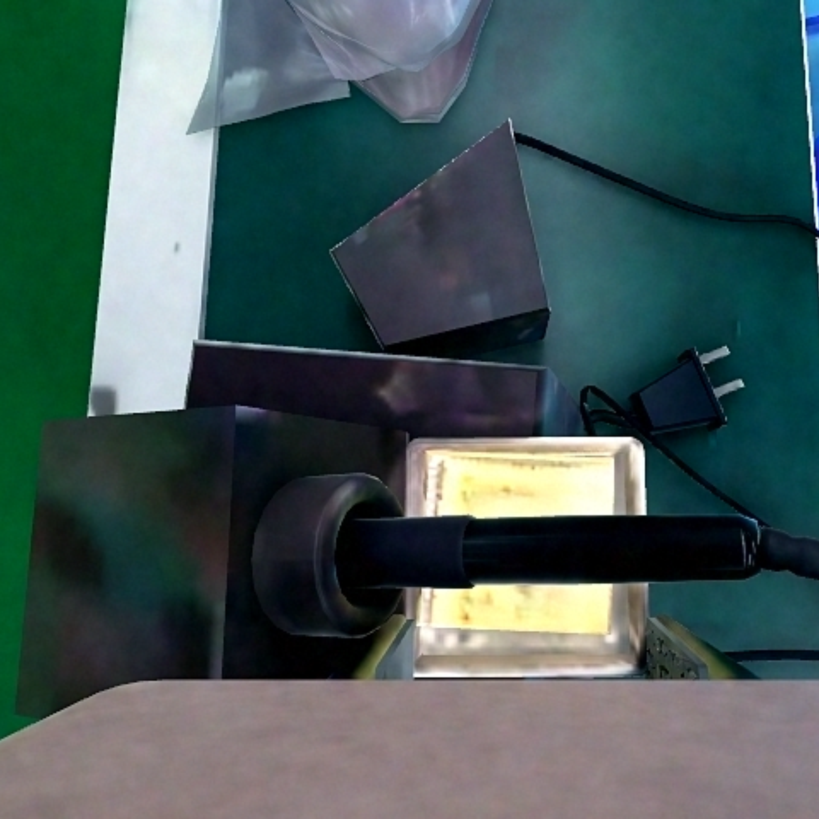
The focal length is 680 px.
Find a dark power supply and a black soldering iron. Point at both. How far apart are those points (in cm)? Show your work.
Dark power supply: pixel (432, 290), depth ≈ 28.0 cm
Black soldering iron: pixel (379, 560), depth ≈ 15.3 cm
Gap across the image ≈ 8.2 cm
Depth gap = 28.0 - 15.3 = 12.7 cm
Distance = √(gap across the image² + depth gap²) = √(8.2² + 12.7²) = 15.1 cm
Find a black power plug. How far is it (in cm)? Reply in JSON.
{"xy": [671, 408], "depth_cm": 30.2}
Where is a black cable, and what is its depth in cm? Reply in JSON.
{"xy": [737, 217], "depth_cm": 33.1}
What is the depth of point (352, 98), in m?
0.346
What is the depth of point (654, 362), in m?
0.325
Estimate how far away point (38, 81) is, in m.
0.346
